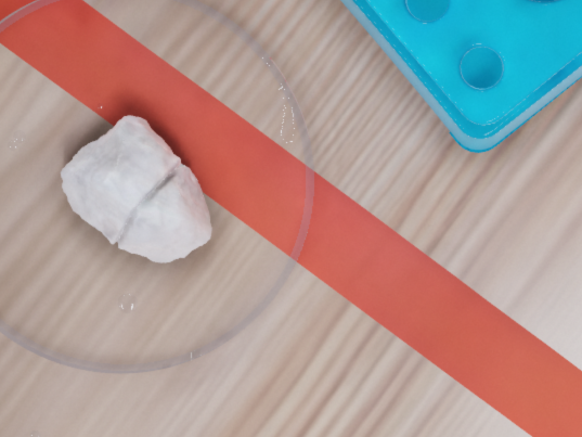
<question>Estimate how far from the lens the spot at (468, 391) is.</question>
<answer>38.6 centimeters.</answer>
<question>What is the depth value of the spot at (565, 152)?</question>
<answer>Close to 37.8 centimeters.</answer>
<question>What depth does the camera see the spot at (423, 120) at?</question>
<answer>38.0 centimeters or so.</answer>
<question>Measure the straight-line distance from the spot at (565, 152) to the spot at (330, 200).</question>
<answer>Estimated: 5.7 centimeters.</answer>
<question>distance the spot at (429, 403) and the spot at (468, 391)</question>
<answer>The distance is about 1.0 centimeters.</answer>
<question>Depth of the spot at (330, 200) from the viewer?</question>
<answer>Its depth is about 38.4 centimeters.</answer>
